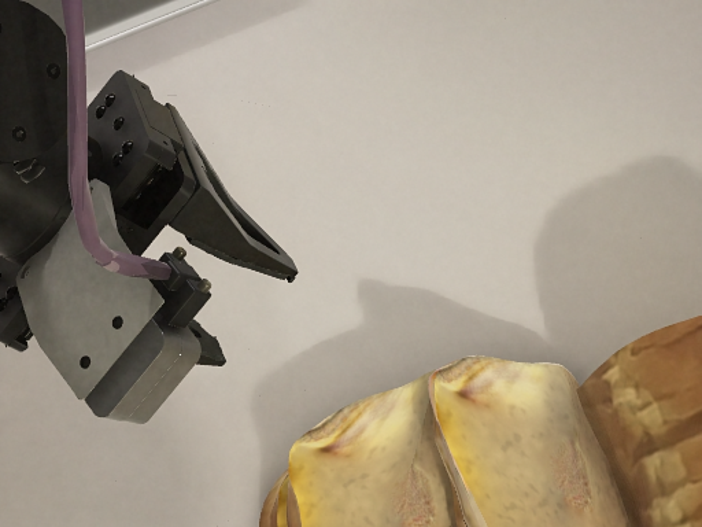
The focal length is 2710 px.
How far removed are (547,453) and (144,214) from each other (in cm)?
26.3

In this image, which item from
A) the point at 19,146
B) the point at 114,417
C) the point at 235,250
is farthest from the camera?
the point at 235,250

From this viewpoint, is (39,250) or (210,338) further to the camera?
(210,338)

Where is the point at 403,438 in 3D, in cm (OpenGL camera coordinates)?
(2.3, -7.8, -120.4)

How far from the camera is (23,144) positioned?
93.1 centimetres

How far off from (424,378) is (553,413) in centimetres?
6.2

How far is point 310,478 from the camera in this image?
119.6cm

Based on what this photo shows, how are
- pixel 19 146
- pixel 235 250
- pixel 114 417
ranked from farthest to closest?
pixel 235 250
pixel 114 417
pixel 19 146

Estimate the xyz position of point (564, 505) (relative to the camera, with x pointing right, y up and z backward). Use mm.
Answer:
(95, -107, -1200)

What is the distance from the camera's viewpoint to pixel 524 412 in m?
1.213

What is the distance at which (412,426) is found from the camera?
120.5cm

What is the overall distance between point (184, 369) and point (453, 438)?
21.5 centimetres

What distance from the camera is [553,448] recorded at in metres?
1.212

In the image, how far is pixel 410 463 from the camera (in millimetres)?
1201

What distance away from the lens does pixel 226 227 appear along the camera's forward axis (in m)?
1.043

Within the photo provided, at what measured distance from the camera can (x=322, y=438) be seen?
47.38 inches

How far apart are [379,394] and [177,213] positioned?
215 millimetres

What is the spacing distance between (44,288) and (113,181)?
4.8 centimetres

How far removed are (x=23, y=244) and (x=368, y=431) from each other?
0.782 ft

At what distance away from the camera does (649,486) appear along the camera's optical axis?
3.885 feet

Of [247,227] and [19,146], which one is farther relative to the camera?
[247,227]

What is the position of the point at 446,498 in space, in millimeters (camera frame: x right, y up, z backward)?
(42, -104, -1197)
